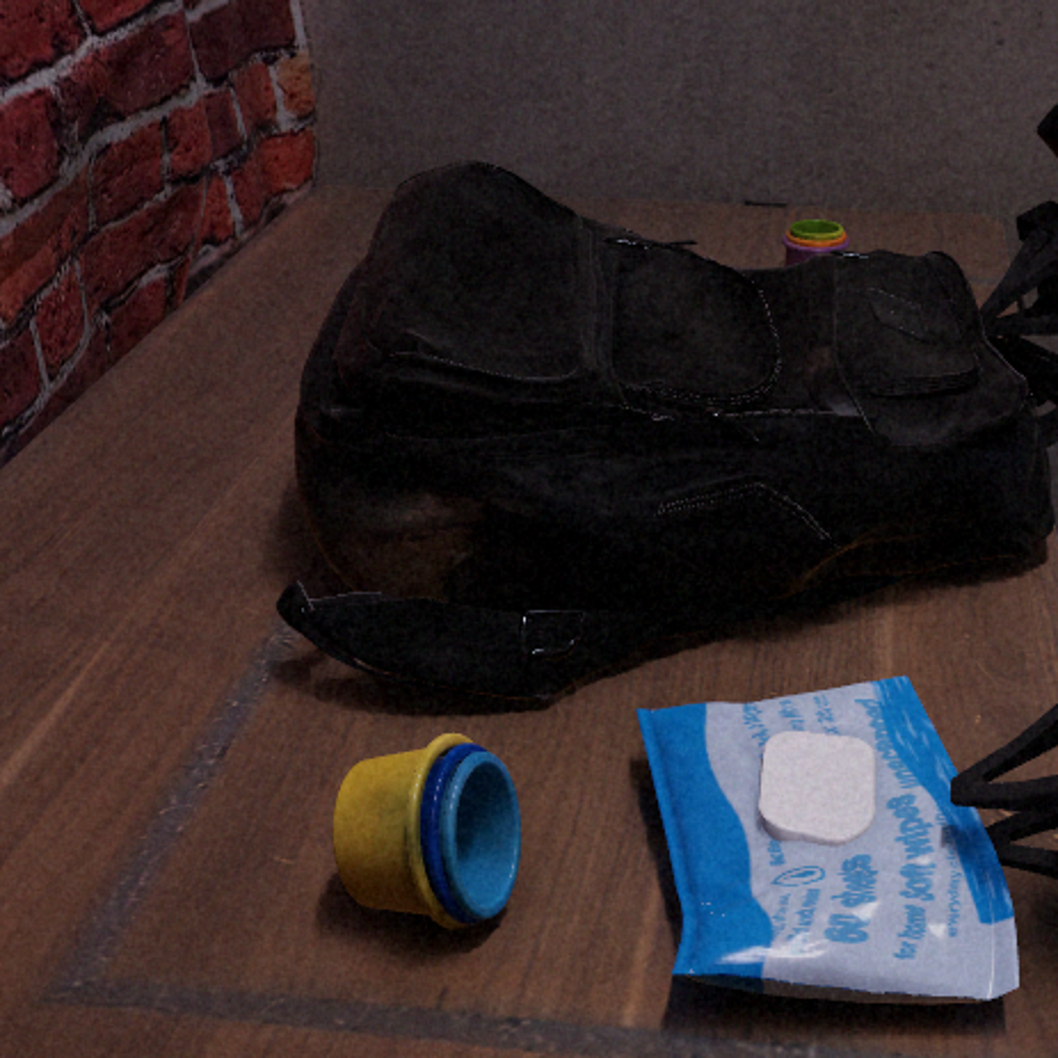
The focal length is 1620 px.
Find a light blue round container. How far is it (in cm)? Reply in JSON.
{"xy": [481, 826], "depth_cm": 76.0}
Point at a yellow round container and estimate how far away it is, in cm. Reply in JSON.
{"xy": [394, 869], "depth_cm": 70.1}
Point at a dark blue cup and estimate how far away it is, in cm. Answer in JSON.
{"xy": [435, 876], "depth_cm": 69.3}
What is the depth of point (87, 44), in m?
1.194
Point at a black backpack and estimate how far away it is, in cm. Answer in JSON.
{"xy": [775, 465], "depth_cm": 90.2}
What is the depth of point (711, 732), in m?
0.795
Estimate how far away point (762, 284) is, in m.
1.104
